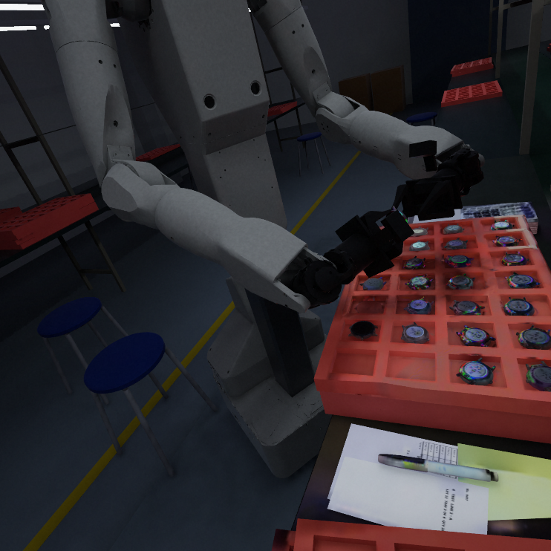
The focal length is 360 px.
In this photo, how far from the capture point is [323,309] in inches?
85.18

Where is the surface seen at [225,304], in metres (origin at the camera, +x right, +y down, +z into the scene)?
(-0.346, 0.199, 2.494)

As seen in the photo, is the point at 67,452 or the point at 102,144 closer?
the point at 102,144

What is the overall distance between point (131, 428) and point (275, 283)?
1557 millimetres

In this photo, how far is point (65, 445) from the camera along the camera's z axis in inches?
68.62

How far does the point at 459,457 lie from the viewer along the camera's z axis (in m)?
0.486

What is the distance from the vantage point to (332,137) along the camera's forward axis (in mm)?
1051

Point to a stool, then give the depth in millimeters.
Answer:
(124,353), 1453 millimeters

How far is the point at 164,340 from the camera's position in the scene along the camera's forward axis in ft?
7.536

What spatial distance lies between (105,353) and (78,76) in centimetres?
111.4

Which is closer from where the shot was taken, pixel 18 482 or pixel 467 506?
pixel 467 506

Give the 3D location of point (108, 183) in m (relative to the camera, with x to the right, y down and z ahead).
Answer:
(-0.317, -0.174, 0.689)

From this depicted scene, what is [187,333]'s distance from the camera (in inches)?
90.74

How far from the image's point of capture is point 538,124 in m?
1.666

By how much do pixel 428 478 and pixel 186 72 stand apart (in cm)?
83.9

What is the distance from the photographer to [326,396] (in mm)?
575

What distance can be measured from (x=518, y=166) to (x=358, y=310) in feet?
3.410

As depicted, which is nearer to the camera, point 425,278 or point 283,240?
point 283,240
